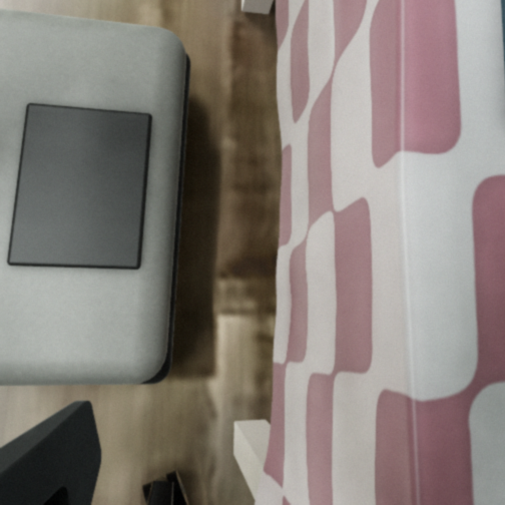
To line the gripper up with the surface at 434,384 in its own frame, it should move 0.042 meters right and 0.070 meters down.
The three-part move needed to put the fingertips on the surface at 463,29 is 0.063 meters right, 0.051 meters up and 0.181 meters forward.
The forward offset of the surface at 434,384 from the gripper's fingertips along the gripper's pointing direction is 0.096 meters.
